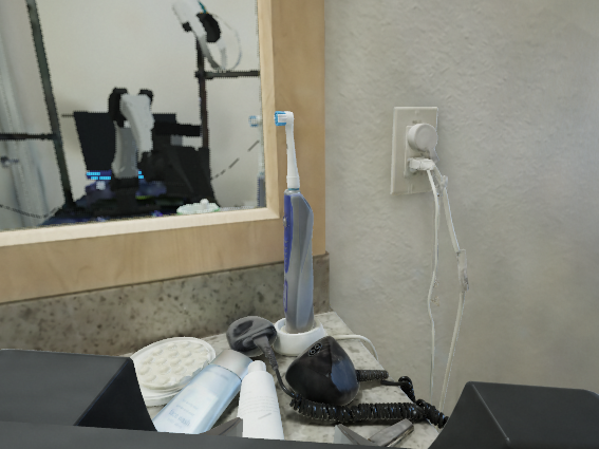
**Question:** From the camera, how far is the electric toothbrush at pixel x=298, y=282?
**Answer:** 35.7 cm

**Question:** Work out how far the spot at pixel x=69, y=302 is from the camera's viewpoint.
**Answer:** 35.2 cm

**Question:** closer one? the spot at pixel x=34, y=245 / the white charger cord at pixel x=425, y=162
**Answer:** the spot at pixel x=34, y=245

